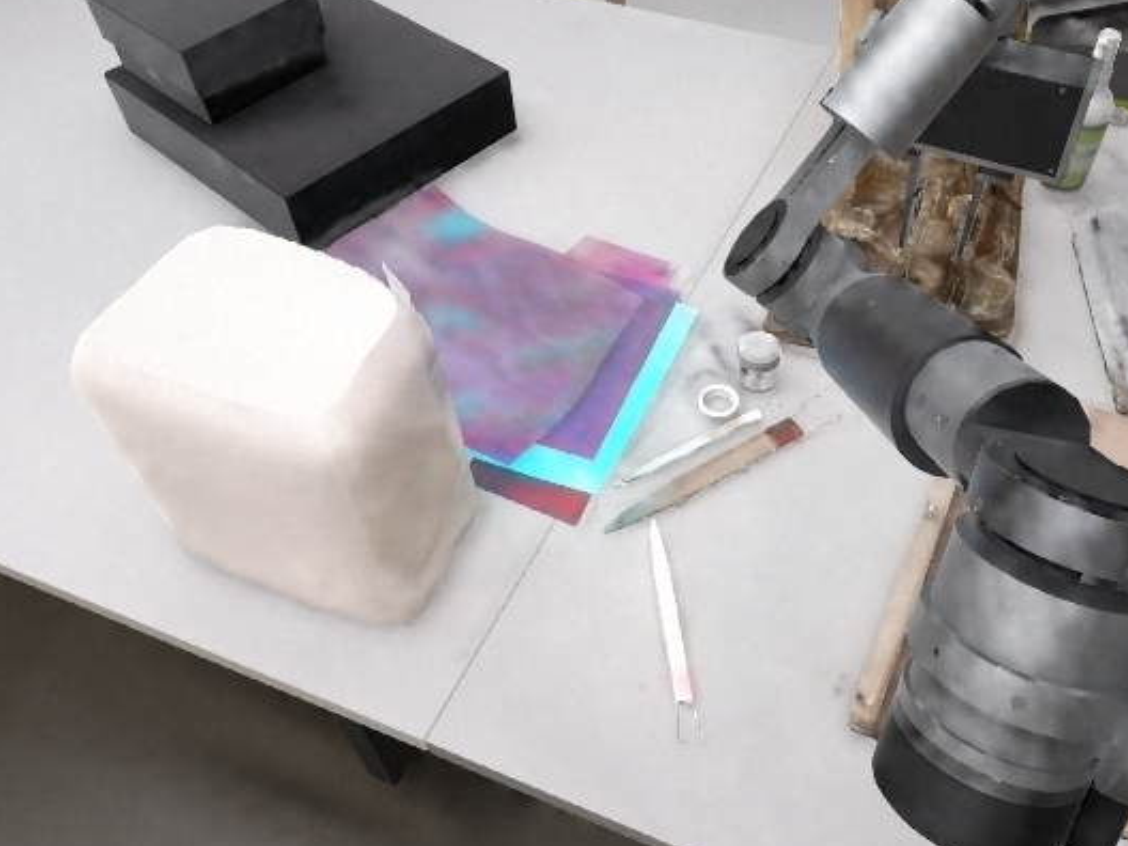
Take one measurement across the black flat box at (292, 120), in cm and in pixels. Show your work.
Real size ~ 39.3 cm
Opposite edges: (190, 172), (452, 41)
Size in pixels = sqrt((452 - 190)**2 + (172 - 41)**2) = 293 px
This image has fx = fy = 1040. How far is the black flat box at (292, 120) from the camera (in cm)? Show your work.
Distance = focal length * real size / size in pixels = 1040 * 39.3 / 293 = 139.5 cm
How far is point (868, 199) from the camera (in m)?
1.20
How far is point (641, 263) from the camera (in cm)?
129.7
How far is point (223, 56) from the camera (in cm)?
128.6
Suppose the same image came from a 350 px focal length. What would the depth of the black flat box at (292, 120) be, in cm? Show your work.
Distance = focal length * real size / size in pixels = 350 * 39.3 / 293 = 46.9 cm
